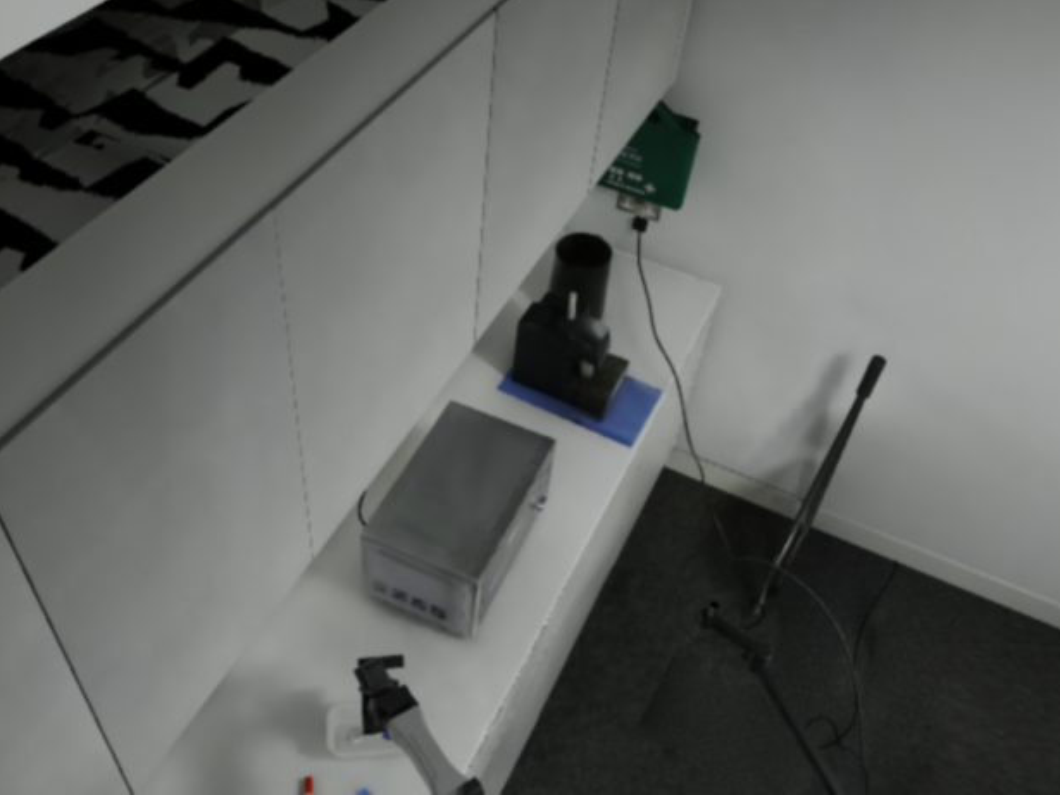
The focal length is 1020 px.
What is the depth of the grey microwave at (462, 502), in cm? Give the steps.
Real span ≈ 49.8 cm
Edges: (403, 608), (508, 422)
Span in the image = √((508 − 403)² + (608 − 422)²) = 214 px
Depth = focal length × real span ÷ span in the image = 1020 × 49.8 ÷ 214 = 237.4 cm
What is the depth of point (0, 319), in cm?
87.7
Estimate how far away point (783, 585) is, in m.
3.575
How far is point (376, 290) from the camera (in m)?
1.545
